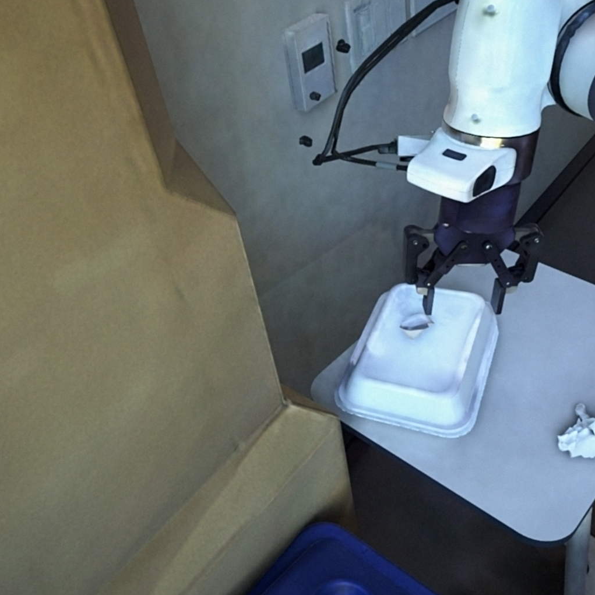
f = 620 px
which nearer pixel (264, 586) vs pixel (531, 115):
pixel (531, 115)
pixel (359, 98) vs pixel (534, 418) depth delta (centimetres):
31.8
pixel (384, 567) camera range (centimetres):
62.9
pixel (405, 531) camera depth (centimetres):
130.8
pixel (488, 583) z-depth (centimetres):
120.5
